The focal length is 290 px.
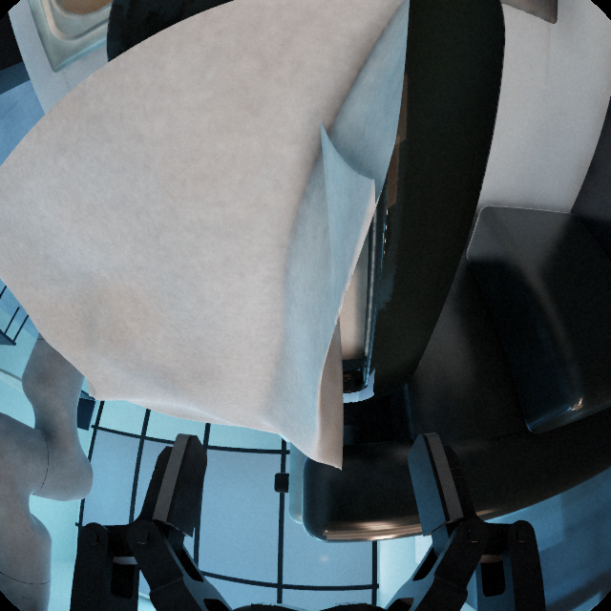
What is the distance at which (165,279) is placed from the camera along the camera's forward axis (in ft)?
0.21

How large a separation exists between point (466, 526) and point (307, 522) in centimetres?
17.9

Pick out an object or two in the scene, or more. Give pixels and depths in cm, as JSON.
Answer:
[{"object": "white sheet", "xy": [180, 212], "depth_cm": 4.8}]

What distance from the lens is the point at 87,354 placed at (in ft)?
0.30

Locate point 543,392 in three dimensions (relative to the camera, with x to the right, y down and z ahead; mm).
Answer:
(196, 72, 173)

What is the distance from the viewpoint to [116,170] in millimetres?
43

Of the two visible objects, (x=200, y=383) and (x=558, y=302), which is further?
(x=558, y=302)

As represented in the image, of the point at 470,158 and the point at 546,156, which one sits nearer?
the point at 470,158

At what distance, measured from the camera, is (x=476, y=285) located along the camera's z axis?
0.31 m

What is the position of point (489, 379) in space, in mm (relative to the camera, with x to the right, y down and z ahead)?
(182, 73, 239)

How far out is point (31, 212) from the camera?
0.05 metres

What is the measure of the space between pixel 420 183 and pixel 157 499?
0.13 metres

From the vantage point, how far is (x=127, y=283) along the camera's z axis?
0.228 ft

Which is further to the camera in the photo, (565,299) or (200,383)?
(565,299)

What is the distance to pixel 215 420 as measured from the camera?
15.7 centimetres

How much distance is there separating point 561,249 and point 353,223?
1.083 ft

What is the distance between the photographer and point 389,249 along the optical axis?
9.2 cm

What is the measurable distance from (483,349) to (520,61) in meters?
0.29
